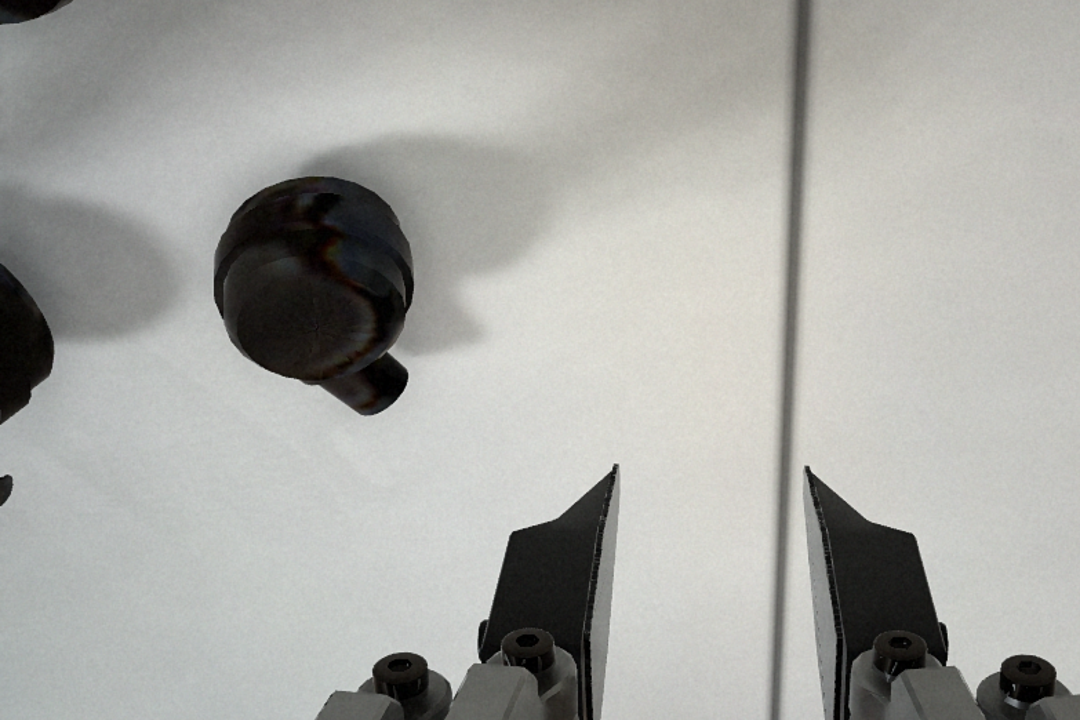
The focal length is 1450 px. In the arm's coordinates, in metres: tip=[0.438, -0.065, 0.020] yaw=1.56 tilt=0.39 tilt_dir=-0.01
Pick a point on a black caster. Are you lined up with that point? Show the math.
Black caster: at (293, 280)
Spot straight below the gripper: (709, 65)
Gap right in the picture ≈ -0.084 m
Gap up in the picture ≈ -0.028 m
Picture right, in the arm's axes = (cos(yaw), sin(yaw)) = (cos(1.56), sin(1.56)) = (0.011, 1.000)
Picture up, in the arm's axes = (-sin(yaw), cos(yaw)) = (-1.000, 0.011)
Move = gap right × picture right + gap up × picture up = -0.084 × (0.011, 1.000) + (-0.028) × (-1.000, 0.011) = (0.027, -0.084) m
Target = tip + move = (0.438, -0.065) + (0.027, -0.084) = (0.465, -0.149) m
Length of the move = √(0.027² + (-0.084)²) = 0.088 m
Lined up (within 0.02 m)? 0.088 ≥ 0.02, so no
